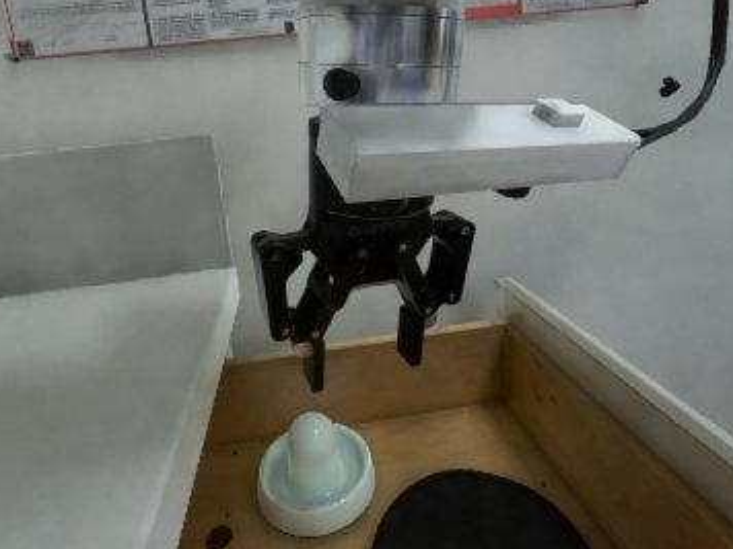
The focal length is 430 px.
What depth would a depth sensor at the camera report for the pale green disc seen at (326,488)?
Answer: 0.41 m.
is the camera less than 0.7 m away from the spot at (167,325)
True or false?
Answer: True.
camera to the spot at (517,142) distance pls
Answer: 0.16 m.
By what amount is the spot at (375,346) deeper than the spot at (655,395)?
Answer: 0.14 m.
camera to the spot at (281,147) longer than camera to the spot at (200,342)? True or false?
Answer: True.
Could you estimate how far the spot at (299,223) is from the camera?
Answer: 0.48 m.
